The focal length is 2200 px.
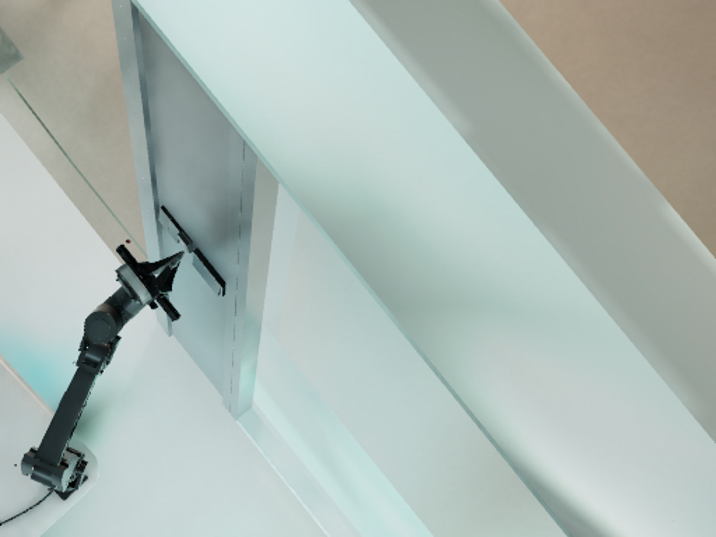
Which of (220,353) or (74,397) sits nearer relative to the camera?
(74,397)

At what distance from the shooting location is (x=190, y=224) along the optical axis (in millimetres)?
3772

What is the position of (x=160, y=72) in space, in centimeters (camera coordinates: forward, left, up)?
(303.5, 27.3, 27.1)

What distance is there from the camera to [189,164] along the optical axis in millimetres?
3351

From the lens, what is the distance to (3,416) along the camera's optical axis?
14.631 ft

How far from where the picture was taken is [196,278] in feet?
13.776

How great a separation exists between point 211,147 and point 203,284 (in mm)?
1103

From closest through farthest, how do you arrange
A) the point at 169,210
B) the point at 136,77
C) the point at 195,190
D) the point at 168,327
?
the point at 136,77
the point at 195,190
the point at 169,210
the point at 168,327

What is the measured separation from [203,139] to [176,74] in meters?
0.176

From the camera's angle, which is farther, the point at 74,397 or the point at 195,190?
the point at 74,397

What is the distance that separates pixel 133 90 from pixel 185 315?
1561mm

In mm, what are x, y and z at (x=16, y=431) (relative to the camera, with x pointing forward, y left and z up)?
(4455, 693, -330)

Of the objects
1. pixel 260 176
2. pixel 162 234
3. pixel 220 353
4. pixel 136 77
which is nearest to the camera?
pixel 260 176

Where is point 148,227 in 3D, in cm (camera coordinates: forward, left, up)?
(421.6, 40.1, 7.9)

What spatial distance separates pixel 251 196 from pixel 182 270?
51.50 inches

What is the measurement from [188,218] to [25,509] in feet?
3.149

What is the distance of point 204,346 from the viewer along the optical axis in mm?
4853

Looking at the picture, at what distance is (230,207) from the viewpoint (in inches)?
126.90

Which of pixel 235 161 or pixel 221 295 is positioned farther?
pixel 221 295

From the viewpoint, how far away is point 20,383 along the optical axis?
447.8 cm

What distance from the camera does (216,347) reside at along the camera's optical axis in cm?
468.5

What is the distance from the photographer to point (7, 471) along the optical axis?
14.565 ft

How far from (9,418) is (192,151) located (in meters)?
1.379
